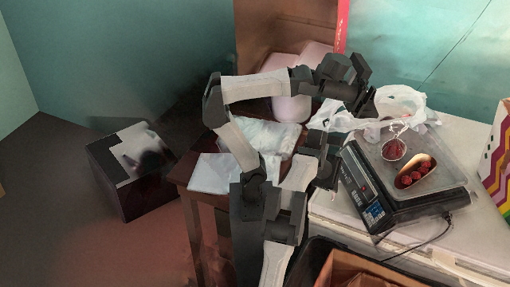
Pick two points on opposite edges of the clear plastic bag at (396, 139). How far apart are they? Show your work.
Real size ≈ 13.0 cm
Opposite edges: (390, 160), (403, 119)
Size in the image = √((403 − 390)² + (160 − 119)²) = 43 px
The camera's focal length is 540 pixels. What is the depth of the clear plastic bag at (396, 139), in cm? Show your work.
Distance = focal length × real size ÷ size in the image = 540 × 13.0 ÷ 43 = 163.3 cm
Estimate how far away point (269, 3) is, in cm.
221.0
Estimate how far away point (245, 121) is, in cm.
227.7
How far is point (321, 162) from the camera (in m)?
1.434
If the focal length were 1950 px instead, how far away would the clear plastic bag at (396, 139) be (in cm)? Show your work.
Distance = focal length × real size ÷ size in the image = 1950 × 13.0 ÷ 43 = 589.5 cm
